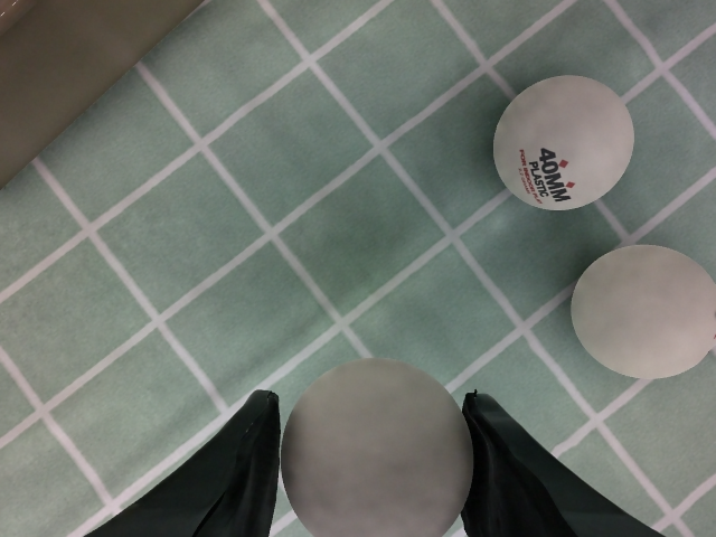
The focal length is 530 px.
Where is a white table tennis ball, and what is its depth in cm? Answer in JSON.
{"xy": [632, 308], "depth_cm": 14.3}
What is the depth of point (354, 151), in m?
0.18
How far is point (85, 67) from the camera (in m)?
0.15
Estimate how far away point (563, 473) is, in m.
0.08
